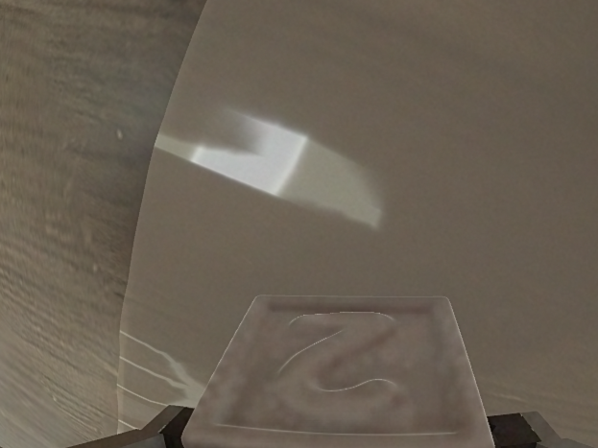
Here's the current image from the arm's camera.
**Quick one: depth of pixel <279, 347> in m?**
0.08

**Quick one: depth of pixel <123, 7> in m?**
0.09

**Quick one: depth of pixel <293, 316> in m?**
0.09

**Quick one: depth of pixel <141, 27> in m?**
0.09

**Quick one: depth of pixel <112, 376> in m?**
0.13

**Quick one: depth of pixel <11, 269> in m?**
0.13

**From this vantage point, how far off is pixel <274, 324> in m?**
0.09

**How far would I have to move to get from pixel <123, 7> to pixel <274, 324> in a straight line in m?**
0.10

